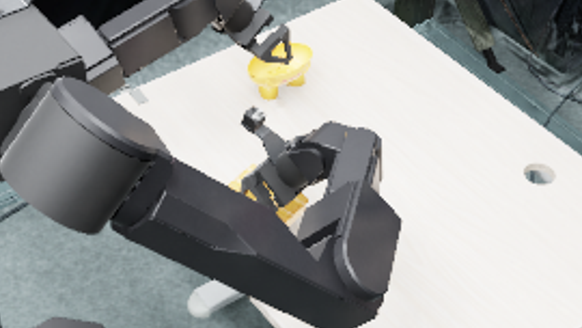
**Question:** i need the depth for point [130, 257]
Roughly is fine. Don't use digits.
**Answer:** two hundred forty-seven centimetres

**Question:** How far away does point [223, 225] sit from the point where this was shot? Roughly is fine. Don't use digits.
**Answer:** one hundred fifteen centimetres

**Question:** Please report the distance between the lens and point [29, 7]. Roughly is fine. Don't use digits.
**Answer:** one hundred sixteen centimetres

**Question:** Kindly provide the distance between point [223, 225] and point [130, 257]. Roughly is fine. Don't use digits.
**Answer:** one hundred thirty-six centimetres

**Question:** Compared with point [44, 268], is point [244, 57] closer to the camera?
**Answer:** yes

